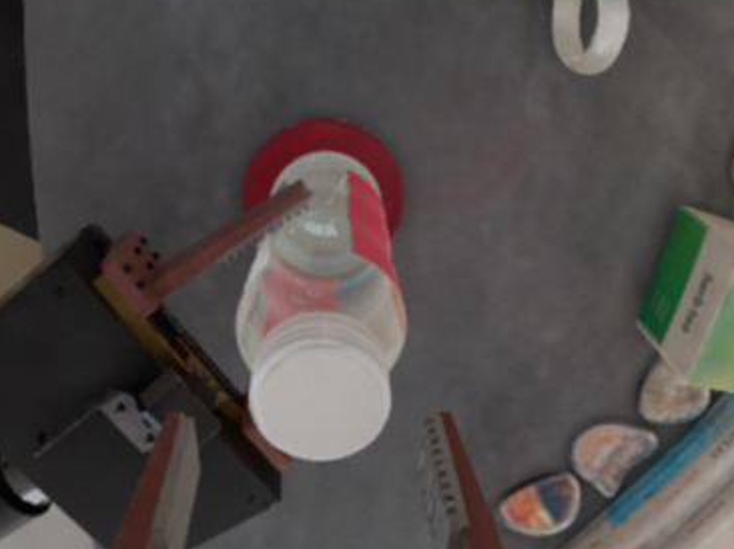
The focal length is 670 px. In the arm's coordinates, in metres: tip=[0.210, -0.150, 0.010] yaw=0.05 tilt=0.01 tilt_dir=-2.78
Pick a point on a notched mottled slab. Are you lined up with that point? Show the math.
Notched mottled slab: pixel (598, 463)
Spot straight below the gripper: (310, 413)
Gap right in the picture ≈ 0.203 m
Gap up in the picture ≈ -0.186 m
Picture right, in the arm's axes = (cos(yaw), sin(yaw)) = (cos(0.05), sin(0.05)) = (0.999, 0.050)
Picture up, in the arm's axes = (-sin(yaw), cos(yaw)) = (-0.050, 0.999)
Move = gap right * picture right + gap up * picture up = 0.203 * (0.999, 0.050) + (-0.186) * (-0.050, 0.999) = (0.212, -0.176) m
New position = tip + move = (0.210, -0.150) + (0.212, -0.176) = (0.422, -0.326) m
Distance to move = sqrt(0.212^2 + (-0.176)^2) = 0.276 m
Lined up (within 0.02 m)? 0.276 >= 0.02, so no
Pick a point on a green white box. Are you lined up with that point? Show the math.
Green white box: pixel (726, 313)
Spot straight below the gripper: (310, 413)
Gap right in the picture ≈ 0.220 m
Gap up in the picture ≈ -0.032 m, ignoring height (the point only appears above the landing spot because of the viewpoint)
Picture right, in the arm's axes = (cos(yaw), sin(yaw)) = (cos(0.05), sin(0.05)) = (0.999, 0.050)
Picture up, in the arm's axes = (-sin(yaw), cos(yaw)) = (-0.050, 0.999)
Move = gap right * picture right + gap up * picture up = 0.220 * (0.999, 0.050) + (-0.032) * (-0.050, 0.999) = (0.221, -0.021) m
New position = tip + move = (0.210, -0.150) + (0.221, -0.021) = (0.431, -0.171) m
Distance to move = sqrt(0.221^2 + (-0.021)^2) = 0.222 m
Lined up (within 0.02 m)? 0.222 >= 0.02, so no
